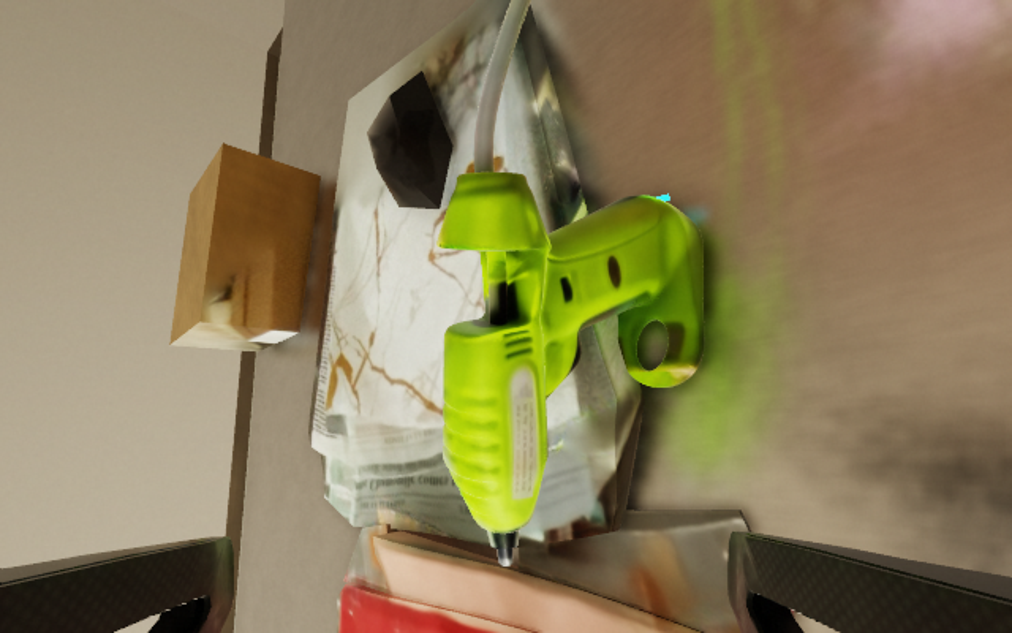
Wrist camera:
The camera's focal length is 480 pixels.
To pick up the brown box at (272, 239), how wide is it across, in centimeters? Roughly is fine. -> 18 cm
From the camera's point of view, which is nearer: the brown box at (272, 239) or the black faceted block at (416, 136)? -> The black faceted block
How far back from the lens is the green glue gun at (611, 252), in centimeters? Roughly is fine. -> 21 cm
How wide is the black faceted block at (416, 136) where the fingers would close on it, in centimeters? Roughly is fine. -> 7 cm
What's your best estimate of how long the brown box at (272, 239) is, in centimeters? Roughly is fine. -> 27 cm
